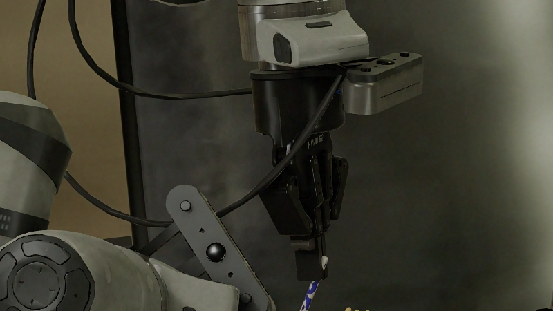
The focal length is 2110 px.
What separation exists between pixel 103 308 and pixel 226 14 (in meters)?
0.786

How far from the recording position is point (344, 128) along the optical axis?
206.1 centimetres

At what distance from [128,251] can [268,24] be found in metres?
0.274

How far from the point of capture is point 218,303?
1.509 metres

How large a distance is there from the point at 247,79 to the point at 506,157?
0.882 feet

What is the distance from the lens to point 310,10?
5.551ft

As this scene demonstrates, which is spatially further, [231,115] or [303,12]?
[231,115]

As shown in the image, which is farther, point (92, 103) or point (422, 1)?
point (92, 103)

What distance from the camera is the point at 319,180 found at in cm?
174.0

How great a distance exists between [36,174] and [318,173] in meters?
0.344

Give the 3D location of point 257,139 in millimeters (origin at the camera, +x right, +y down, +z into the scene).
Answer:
(-19, -16, 2058)

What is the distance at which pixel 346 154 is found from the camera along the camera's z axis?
2.045 metres

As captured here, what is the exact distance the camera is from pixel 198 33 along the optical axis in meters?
2.130

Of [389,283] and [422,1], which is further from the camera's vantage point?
[422,1]

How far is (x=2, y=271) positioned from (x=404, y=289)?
0.649 metres

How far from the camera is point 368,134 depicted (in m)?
2.057

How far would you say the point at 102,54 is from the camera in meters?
3.142

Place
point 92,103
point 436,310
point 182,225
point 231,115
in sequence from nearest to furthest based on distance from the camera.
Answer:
point 182,225 → point 436,310 → point 231,115 → point 92,103

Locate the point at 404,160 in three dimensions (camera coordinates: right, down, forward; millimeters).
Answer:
(123, 5, 2039)

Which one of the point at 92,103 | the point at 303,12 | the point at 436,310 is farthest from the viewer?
the point at 92,103

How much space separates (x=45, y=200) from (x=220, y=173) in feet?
1.893

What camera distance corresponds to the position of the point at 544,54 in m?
2.100

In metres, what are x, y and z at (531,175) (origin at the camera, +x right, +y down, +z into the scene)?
(0.244, 0.019, 2.025)
